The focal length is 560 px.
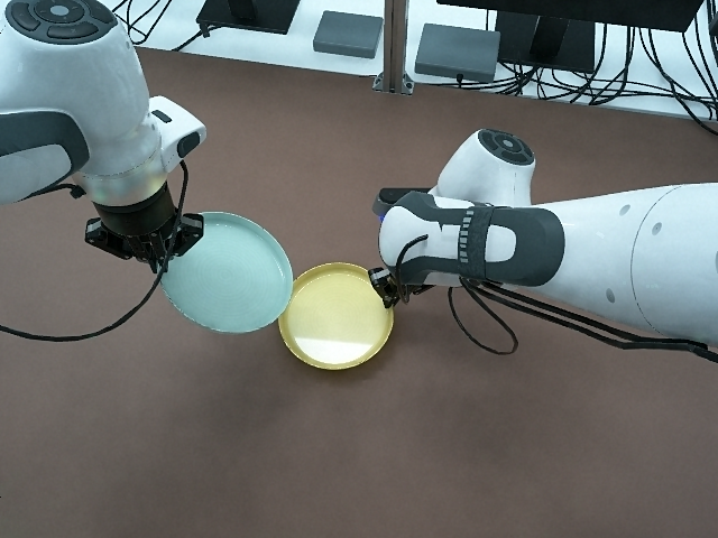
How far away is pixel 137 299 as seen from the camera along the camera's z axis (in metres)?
0.955

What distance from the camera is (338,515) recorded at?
78.8 centimetres

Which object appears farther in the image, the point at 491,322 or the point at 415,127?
the point at 415,127

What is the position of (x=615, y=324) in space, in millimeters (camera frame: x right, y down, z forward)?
(417, 90, 912)

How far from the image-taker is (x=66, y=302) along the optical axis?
0.956 meters

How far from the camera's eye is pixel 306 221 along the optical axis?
1021 millimetres

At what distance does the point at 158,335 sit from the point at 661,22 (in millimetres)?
1077

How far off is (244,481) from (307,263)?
0.366 meters

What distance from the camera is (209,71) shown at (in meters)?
1.210

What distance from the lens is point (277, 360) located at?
0.897 metres

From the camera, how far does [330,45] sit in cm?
122.6

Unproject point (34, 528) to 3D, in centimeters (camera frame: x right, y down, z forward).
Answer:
(-45.7, 36.5, 78.9)

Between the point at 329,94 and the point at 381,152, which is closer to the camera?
the point at 381,152

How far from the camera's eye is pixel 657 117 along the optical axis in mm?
1118

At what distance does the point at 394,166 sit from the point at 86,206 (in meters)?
0.582

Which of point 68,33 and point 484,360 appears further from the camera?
point 484,360

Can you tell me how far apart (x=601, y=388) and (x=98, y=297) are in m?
0.835

